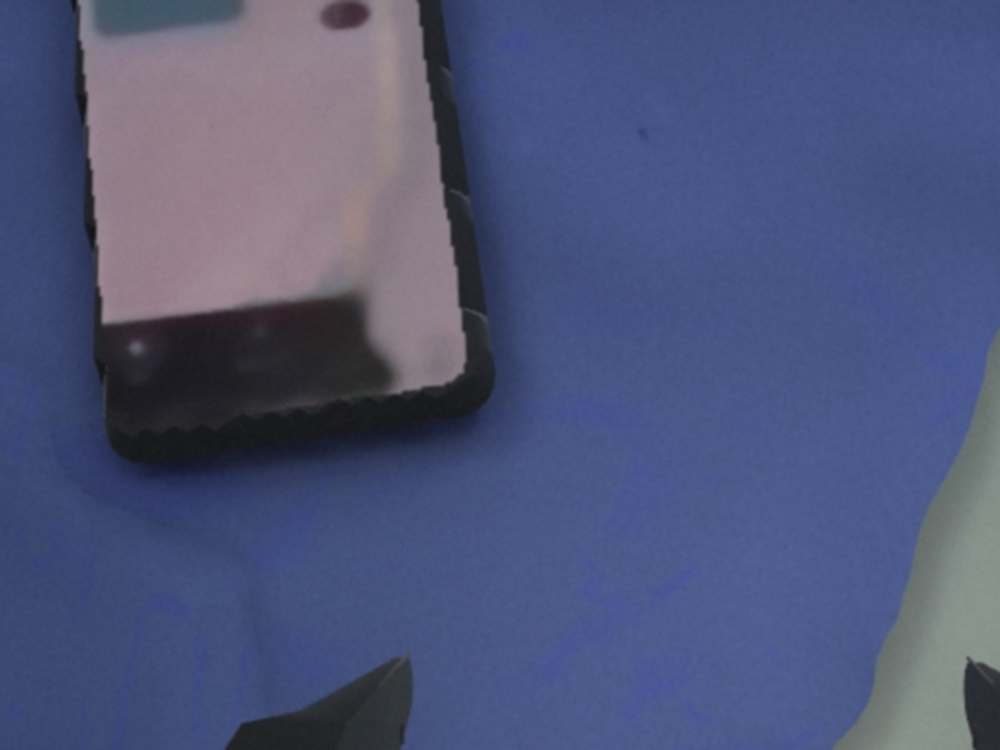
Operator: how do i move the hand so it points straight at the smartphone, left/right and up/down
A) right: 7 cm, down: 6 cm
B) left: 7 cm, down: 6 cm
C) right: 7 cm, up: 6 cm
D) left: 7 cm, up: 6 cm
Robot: D)
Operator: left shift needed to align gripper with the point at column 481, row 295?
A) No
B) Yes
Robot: B)
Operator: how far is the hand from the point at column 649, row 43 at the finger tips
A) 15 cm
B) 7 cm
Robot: A)
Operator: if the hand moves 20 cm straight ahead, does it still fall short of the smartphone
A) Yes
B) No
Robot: B)
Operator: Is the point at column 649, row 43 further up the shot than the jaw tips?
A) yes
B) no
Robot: A)
